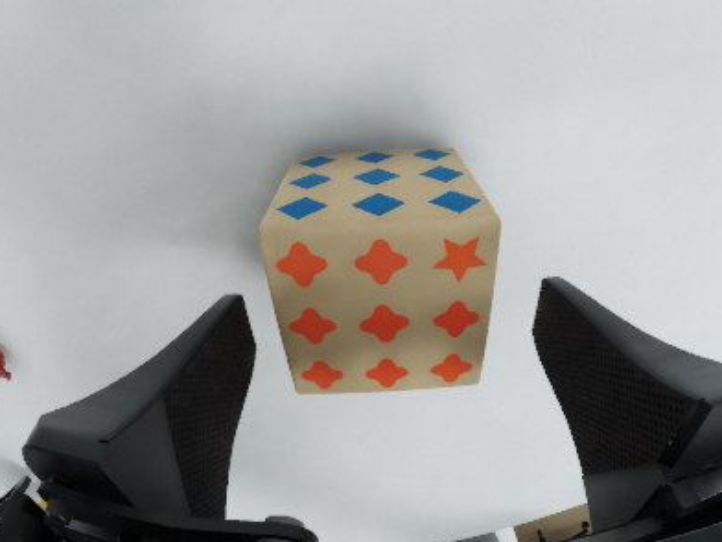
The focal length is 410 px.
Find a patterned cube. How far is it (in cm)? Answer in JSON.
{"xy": [402, 236], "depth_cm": 9.1}
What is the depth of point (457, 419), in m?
0.218
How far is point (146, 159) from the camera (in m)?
0.128
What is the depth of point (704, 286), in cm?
19.0
